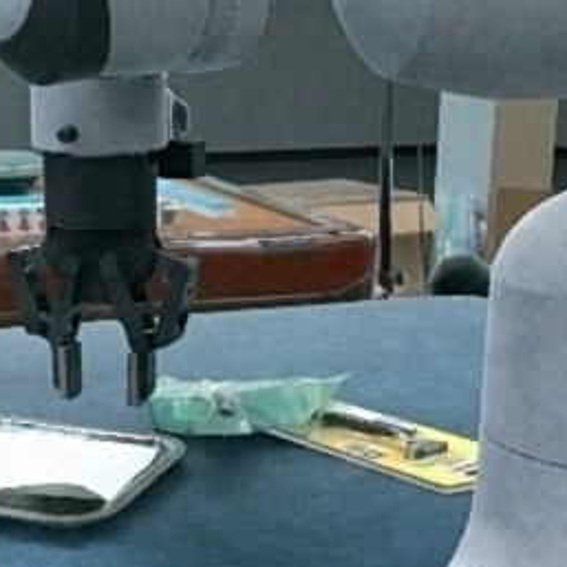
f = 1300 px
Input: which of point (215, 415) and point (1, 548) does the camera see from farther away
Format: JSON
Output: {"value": "point (215, 415)"}
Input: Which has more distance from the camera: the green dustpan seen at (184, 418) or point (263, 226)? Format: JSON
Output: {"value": "point (263, 226)"}
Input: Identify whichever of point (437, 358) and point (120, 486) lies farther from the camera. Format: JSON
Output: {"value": "point (437, 358)"}
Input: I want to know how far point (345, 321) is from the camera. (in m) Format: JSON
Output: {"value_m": 1.419}
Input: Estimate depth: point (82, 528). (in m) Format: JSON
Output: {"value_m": 0.830}
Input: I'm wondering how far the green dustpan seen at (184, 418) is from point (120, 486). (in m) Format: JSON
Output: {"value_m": 0.069}
